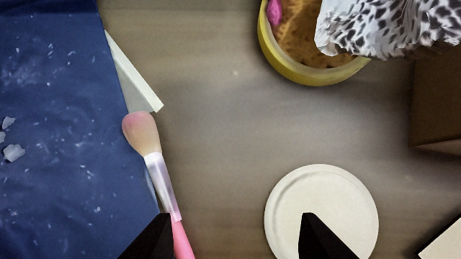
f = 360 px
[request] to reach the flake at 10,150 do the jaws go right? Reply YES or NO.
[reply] NO
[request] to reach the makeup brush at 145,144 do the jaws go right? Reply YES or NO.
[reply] NO
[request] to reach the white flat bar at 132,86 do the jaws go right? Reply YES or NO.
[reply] NO
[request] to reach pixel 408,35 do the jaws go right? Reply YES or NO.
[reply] YES
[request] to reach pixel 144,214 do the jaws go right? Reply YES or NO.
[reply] NO
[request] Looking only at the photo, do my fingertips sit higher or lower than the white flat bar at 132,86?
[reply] lower
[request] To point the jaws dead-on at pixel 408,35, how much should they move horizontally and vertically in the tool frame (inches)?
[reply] right: 3.5 inches / up: 0.9 inches
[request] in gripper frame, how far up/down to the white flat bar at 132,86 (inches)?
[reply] down: 1.4 inches
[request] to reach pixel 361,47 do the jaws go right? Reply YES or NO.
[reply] YES
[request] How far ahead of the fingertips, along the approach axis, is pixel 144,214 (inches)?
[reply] 4.7 inches
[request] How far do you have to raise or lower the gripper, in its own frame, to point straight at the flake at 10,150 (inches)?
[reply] down: 2.8 inches
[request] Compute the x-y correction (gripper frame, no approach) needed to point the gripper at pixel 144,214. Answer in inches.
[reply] left: 2.5 inches / down: 4.2 inches
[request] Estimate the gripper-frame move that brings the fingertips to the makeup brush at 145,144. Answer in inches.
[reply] left: 2.4 inches / down: 2.4 inches / forward: 5.4 inches
